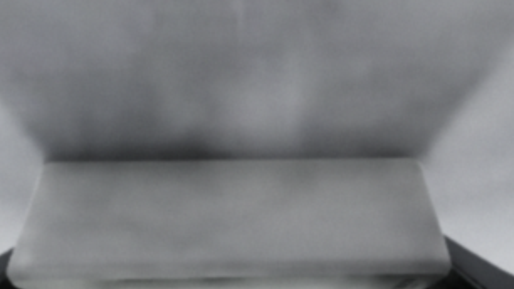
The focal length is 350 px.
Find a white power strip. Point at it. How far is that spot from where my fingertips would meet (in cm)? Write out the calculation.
Where the fingertips would meet: pixel (234, 227), depth ≈ 10.2 cm
White power strip: pixel (108, 224), depth ≈ 6.9 cm
Forward = object depth - fingertip depth = 6.9 - 10.2 = -3.3 cm
Right of the fingertips ≈ -2.4 cm
Down from the fingertips ≈ -0.6 cm
Distance = √(forward² + right² + down²) = √((-3.3)² + (-2.4)² + (-0.6)²) = 4.1 cm
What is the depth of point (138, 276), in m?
0.065
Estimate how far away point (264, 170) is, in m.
0.076
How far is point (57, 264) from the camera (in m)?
0.064
